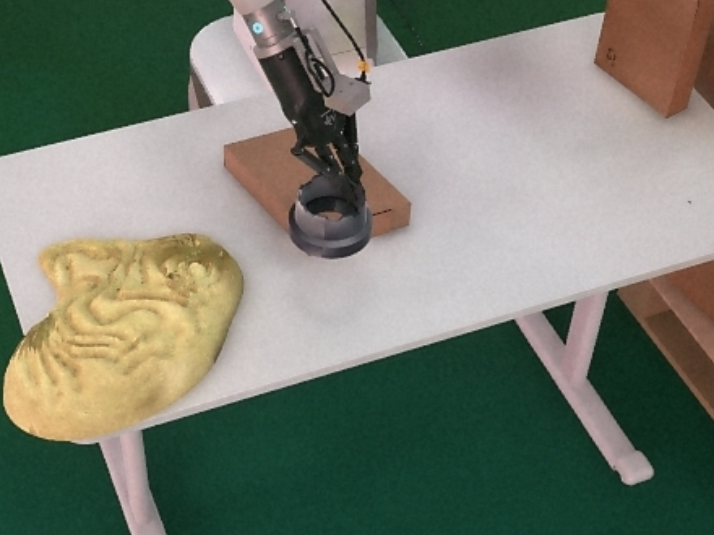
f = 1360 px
The photo places the spot at (708, 133) at a depth of 2.28 metres.
Straight-line distance, the small brown cardboard box near (638, 29) to the spot at (313, 480): 1.02 metres.
The camera sees the small brown cardboard box near (638, 29) at a depth of 2.26 metres.
Relative to the camera, the spot at (524, 86) is deeper than the spot at (62, 294) by 0.41 metres.
The spot at (313, 480) has a depth from the camera of 2.60 metres.
From the viewpoint of this photo, the spot at (442, 354) is 2.83 metres away.
The distance from the camera to the spot at (573, 245) comes out to 2.09 metres.
